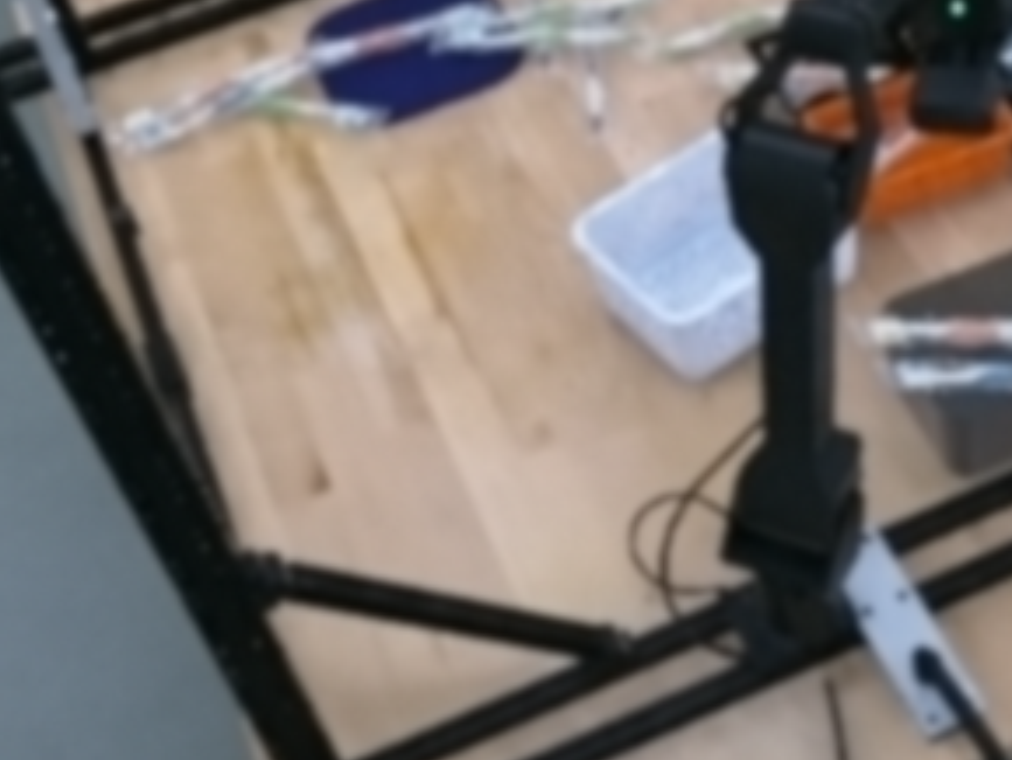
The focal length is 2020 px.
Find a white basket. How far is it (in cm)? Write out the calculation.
Location: (684, 330)
Edges: (637, 179), (744, 349)
Span in the image = sqrt((744 - 637)**2 + (349 - 179)**2) = 201 px
Real span ~ 16.5 cm
Depth = focal length * real span / span in the image = 2020 * 16.5 / 201 = 165.8 cm
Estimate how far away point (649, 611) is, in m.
1.46
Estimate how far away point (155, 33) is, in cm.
195.8
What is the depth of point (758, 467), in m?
1.32
